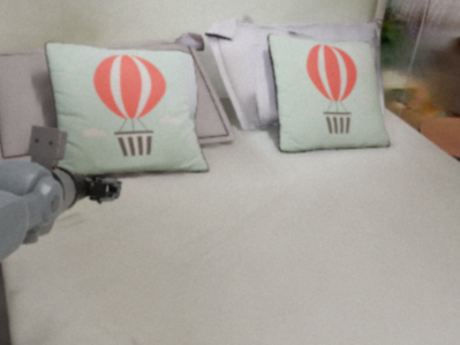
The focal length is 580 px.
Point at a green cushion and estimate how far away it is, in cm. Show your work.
Location: (144, 124)
Edges: (54, 108), (197, 105)
Apparent span = √((197 − 54)² + (108 − 105)²) = 143 px
Actual span ≈ 41.2 cm
Distance = focal length × actual span / apparent span = 580 × 41.2 / 143 = 167.1 cm
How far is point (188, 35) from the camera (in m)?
2.084
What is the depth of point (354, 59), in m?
2.090
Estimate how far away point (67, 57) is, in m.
1.686
